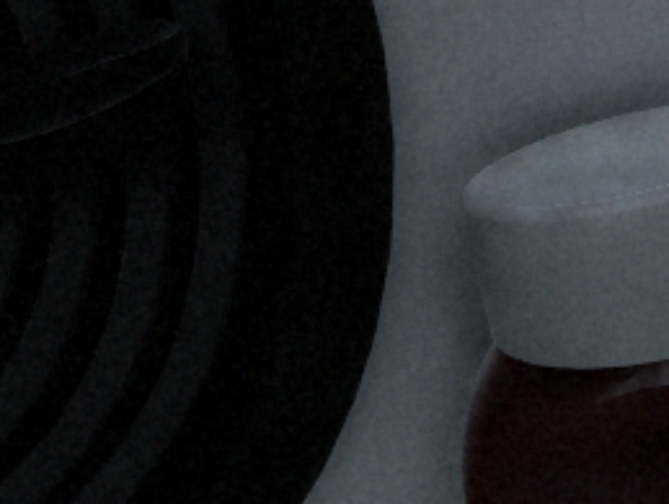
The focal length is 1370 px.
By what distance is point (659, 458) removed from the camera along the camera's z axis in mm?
183

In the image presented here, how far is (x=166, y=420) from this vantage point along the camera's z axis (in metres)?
0.24

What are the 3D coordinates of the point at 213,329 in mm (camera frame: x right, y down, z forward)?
(-20, 13, 235)

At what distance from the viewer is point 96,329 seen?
27.4 centimetres

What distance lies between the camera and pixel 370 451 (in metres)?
0.25

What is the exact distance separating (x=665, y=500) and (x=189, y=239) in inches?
4.35

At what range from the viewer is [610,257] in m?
0.18

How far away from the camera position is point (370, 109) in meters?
0.23

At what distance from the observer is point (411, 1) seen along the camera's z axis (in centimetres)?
22.3

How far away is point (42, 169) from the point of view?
10.68 inches

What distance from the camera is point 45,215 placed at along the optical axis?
0.27 metres

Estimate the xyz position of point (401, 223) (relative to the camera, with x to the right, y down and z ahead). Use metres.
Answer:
(0.012, -0.005, 0.234)

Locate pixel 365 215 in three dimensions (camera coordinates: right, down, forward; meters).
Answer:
(0.005, -0.006, 0.231)
